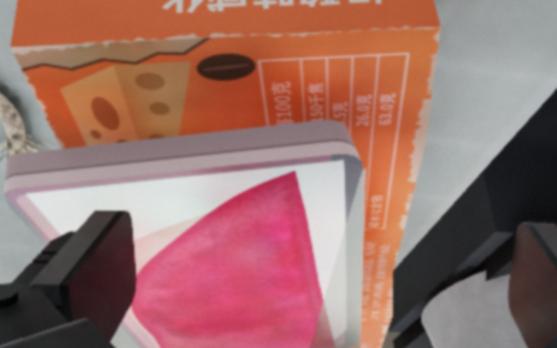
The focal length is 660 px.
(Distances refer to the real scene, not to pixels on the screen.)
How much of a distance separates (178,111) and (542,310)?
0.085 metres

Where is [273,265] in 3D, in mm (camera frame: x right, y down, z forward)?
(-1, 25, 183)

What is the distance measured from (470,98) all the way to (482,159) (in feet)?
0.130

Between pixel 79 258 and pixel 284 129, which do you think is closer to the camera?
pixel 79 258

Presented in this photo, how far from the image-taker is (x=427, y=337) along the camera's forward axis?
15.85 inches

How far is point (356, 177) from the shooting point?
0.480 feet

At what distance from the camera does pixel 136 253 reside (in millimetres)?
176

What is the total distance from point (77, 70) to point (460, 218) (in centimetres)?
25.7

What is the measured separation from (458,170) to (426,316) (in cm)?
14.1

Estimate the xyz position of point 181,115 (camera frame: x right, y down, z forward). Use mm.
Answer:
(-21, -13, 146)

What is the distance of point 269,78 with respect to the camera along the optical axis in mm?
137

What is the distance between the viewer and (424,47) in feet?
0.426

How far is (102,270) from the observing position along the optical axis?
5.10 inches

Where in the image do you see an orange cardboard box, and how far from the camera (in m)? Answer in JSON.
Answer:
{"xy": [212, 47], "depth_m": 0.129}

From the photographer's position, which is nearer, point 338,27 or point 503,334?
point 338,27

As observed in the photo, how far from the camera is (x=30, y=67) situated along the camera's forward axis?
13.3 cm

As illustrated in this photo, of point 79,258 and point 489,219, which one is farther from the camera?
point 489,219

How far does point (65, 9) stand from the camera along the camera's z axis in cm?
13.4
